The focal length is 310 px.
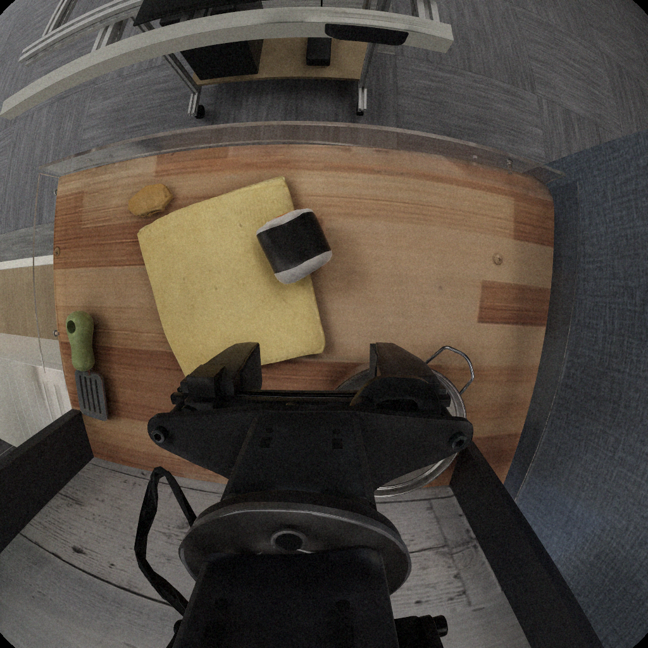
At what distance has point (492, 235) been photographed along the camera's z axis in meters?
0.183

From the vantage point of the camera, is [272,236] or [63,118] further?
[63,118]

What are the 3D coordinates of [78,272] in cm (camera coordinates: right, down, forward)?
(-19.1, -4.0, 18.5)

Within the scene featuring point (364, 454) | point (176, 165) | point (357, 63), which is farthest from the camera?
point (357, 63)

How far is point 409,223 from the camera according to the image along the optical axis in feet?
0.598

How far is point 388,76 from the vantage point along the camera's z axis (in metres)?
0.666

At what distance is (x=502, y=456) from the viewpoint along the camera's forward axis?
219 millimetres

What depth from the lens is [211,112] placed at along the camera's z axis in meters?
0.684

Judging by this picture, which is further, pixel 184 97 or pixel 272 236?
pixel 184 97

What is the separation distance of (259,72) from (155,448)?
829 mm

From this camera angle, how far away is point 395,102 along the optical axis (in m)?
0.684

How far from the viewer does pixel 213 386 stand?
97mm

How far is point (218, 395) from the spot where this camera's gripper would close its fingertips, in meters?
0.057

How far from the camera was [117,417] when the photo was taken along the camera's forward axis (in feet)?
0.685

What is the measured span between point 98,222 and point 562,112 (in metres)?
1.292

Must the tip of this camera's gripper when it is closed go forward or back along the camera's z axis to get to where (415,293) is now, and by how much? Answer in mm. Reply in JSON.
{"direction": "forward", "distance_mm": 43}

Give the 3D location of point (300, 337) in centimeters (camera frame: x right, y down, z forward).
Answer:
(-1.4, 0.8, 18.7)

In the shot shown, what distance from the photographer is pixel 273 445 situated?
6.6 centimetres

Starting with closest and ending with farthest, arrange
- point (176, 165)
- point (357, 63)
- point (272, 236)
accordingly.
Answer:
point (272, 236) → point (176, 165) → point (357, 63)

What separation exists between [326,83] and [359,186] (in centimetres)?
76.0

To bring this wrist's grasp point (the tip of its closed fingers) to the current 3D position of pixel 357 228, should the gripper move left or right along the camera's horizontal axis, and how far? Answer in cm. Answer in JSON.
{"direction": "right", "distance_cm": 2.5}

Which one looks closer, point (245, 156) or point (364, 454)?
point (364, 454)

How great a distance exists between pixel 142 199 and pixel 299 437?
0.190 metres

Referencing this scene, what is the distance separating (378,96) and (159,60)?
0.715 metres

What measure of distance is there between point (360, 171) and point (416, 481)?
0.211 meters

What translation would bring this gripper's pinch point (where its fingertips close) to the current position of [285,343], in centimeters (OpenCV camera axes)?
(-1.9, -0.8, 4.0)

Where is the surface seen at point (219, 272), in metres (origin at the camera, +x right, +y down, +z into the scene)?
(-0.064, -0.031, 0.179)
